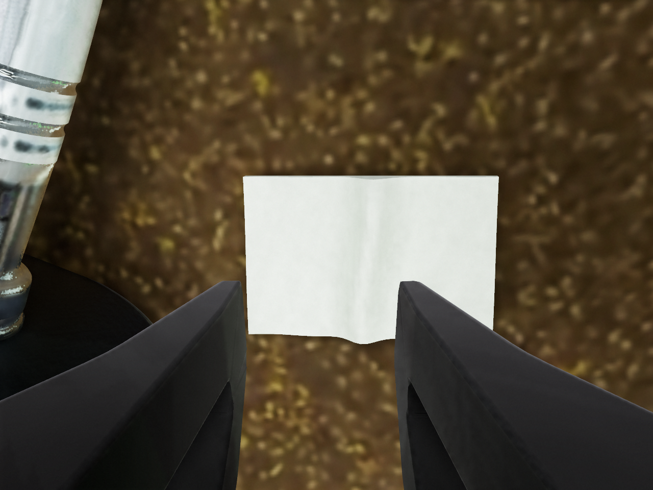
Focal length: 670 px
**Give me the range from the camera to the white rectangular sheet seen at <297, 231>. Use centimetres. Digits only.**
20.6

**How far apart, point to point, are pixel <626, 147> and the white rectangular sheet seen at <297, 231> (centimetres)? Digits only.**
9.9

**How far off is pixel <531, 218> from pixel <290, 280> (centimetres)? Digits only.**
7.6

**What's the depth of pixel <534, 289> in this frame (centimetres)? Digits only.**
20.5

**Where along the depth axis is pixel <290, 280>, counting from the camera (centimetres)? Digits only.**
21.0

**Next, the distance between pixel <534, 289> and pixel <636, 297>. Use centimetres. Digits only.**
3.0

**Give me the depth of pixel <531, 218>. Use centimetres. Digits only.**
20.1

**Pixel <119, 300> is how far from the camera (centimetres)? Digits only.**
21.3

